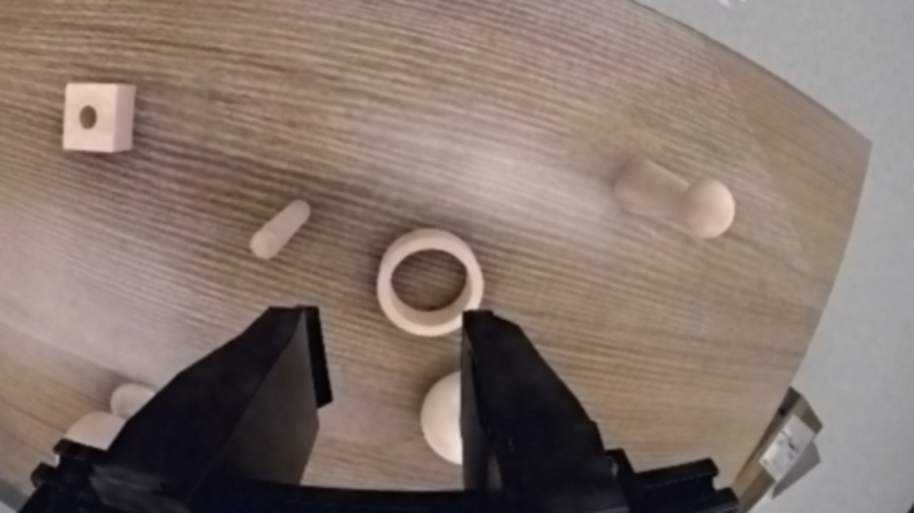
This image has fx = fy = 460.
- Guess how far the thin wooden dowel near column 274, row 241 is from the lens. [mm] Digits only.
= 133
- What's the minimum gripper opening that fits around the wooden ring in mm? Digits only.
= 40
